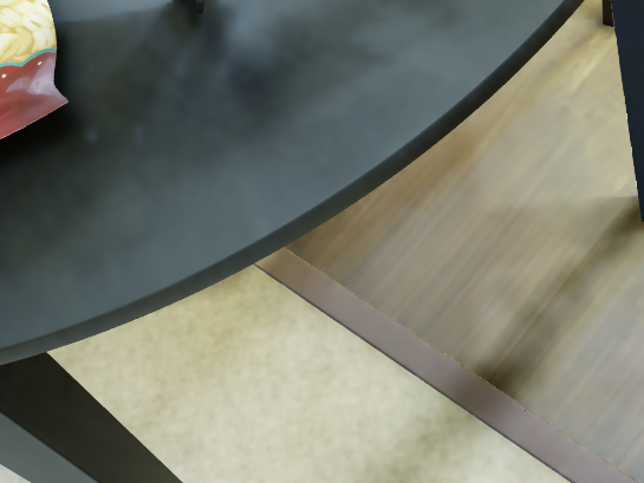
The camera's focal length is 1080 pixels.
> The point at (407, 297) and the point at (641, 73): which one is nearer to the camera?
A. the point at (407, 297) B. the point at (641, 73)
B
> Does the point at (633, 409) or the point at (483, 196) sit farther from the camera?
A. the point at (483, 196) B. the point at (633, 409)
A
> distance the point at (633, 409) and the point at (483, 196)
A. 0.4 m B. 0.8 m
A
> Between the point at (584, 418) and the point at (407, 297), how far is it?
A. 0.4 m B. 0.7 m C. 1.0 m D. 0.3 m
D
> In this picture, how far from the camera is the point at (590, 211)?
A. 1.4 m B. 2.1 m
A
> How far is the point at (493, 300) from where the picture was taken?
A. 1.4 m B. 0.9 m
A
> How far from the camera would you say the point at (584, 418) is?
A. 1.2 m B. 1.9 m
A
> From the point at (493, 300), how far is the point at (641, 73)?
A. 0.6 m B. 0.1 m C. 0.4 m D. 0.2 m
C
